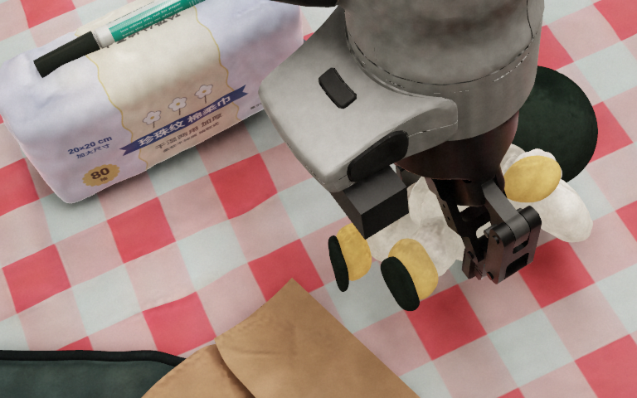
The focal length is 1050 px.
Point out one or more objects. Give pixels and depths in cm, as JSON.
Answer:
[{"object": "marker pen", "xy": [168, 7], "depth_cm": 71.0}]

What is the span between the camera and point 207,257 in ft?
2.440

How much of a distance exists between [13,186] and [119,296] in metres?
0.134

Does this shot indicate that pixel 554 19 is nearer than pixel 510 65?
No

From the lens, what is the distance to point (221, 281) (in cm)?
73.4

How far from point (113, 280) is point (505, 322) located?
0.276 meters

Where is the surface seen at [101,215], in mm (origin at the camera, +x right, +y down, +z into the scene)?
(-160, 13, 771)

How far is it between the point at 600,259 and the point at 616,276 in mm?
16

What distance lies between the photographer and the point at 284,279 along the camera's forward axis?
2.392 feet

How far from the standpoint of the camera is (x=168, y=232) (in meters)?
0.757

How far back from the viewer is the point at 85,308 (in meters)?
0.737

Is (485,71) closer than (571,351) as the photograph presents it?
Yes

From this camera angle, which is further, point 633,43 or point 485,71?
point 633,43

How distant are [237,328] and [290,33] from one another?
20.7cm

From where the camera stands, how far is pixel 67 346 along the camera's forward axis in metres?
0.724

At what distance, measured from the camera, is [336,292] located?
71.9 cm

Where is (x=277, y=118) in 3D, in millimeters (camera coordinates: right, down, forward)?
(-19, -37, 479)

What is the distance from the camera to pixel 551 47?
2.617 feet
